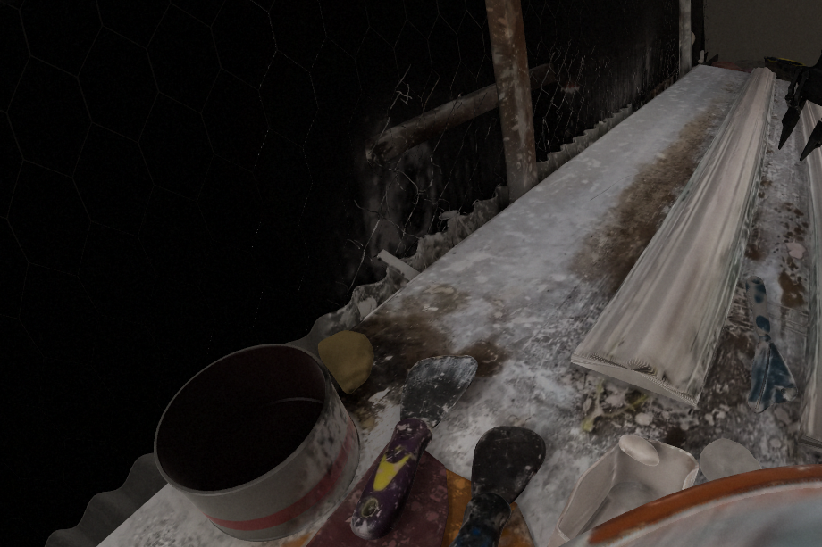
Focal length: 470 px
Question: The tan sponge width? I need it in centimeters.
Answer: 5.3 cm

